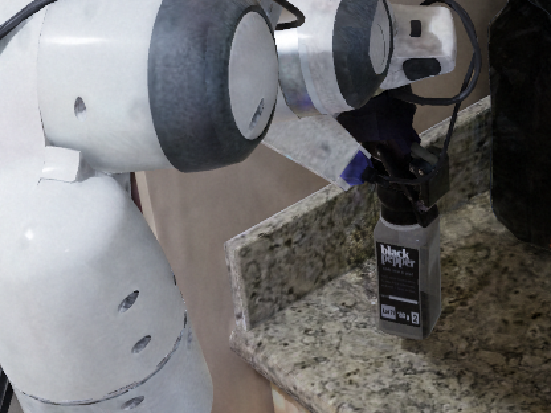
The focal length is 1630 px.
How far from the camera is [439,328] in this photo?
1.640 m

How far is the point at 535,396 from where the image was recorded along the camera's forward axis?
1545 millimetres

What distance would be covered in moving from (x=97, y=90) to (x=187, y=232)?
0.744 meters

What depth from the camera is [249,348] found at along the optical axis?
1.661 metres

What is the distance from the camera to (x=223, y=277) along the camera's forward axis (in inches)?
64.60

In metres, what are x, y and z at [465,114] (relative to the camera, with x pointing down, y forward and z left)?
(-0.099, 1.757, -0.204)

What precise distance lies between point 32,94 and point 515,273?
93.1 cm

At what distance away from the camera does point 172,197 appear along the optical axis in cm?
155.3

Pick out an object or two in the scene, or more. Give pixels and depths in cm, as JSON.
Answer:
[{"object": "spice grinder", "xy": [403, 254], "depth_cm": 151.4}]

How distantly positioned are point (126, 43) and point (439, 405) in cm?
79.4

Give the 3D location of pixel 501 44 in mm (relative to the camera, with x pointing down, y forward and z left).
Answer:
(-163, 1651, -227)

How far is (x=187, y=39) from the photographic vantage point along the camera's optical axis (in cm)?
83.1

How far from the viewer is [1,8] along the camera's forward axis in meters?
0.872

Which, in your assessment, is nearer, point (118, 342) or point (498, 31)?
point (118, 342)

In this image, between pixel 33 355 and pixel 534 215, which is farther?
pixel 534 215

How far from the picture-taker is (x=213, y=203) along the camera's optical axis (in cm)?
159.0

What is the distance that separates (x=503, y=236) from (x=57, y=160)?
3.145ft

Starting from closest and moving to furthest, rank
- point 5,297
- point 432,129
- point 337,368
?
point 5,297 → point 337,368 → point 432,129
